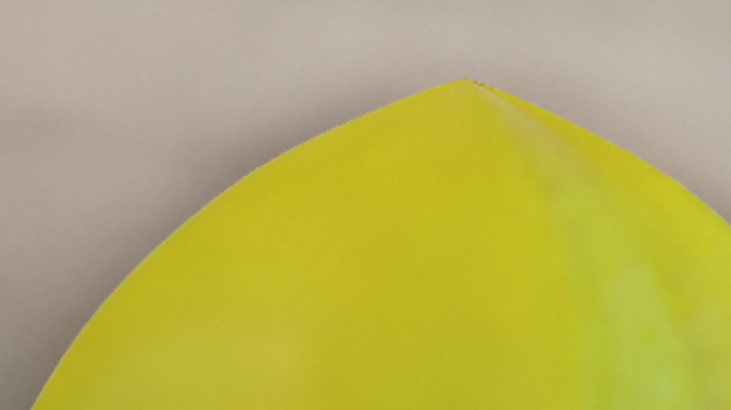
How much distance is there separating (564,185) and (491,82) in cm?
3.8

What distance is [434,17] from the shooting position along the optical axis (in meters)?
0.102

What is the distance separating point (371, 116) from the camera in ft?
0.235

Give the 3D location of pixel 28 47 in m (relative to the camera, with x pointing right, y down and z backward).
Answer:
(-0.026, -0.012, -0.105)

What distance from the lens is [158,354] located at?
0.066 metres

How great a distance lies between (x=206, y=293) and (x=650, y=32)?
0.157 feet

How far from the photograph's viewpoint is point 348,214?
6.6cm

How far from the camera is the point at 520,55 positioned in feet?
0.333

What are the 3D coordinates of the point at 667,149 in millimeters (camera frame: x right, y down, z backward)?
(23, -4, -101)

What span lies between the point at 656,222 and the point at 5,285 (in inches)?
2.24

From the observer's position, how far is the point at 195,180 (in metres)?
0.105

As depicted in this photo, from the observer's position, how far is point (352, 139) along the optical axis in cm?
7.0

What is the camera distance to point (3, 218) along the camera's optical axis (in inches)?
4.19

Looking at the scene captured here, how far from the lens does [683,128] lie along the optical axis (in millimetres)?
101

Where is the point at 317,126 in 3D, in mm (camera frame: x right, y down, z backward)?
(-4, -6, -103)

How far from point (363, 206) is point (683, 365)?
0.018 meters

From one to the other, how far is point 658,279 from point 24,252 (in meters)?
0.057
